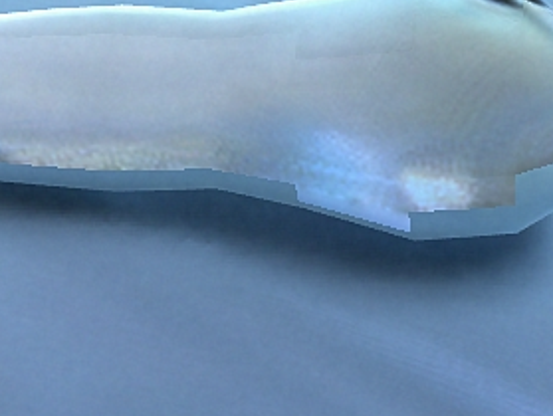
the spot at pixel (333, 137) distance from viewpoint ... 0.494 m.
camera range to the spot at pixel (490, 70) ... 0.488 m.
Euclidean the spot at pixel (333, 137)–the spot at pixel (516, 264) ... 0.051 m.
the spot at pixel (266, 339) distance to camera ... 0.487 m.
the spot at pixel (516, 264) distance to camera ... 0.516 m.
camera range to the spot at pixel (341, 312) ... 0.499 m.
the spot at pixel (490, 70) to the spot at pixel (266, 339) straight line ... 0.068 m.
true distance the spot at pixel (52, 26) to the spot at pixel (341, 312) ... 0.082 m.
